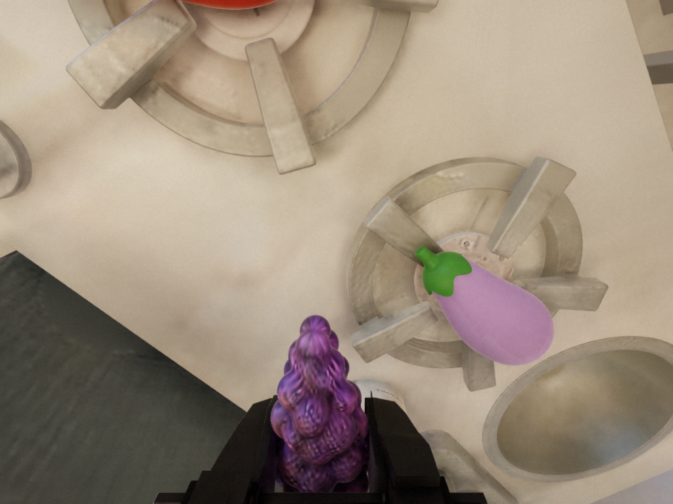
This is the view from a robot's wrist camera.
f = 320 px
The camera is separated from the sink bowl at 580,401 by 30.2 centimeters.
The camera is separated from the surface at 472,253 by 16.6 centimeters.
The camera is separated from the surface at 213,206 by 16.2 centimeters.
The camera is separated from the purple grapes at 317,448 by 10.1 centimeters.
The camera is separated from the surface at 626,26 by 13.8 centimeters.
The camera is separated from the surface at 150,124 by 14.5 centimeters.
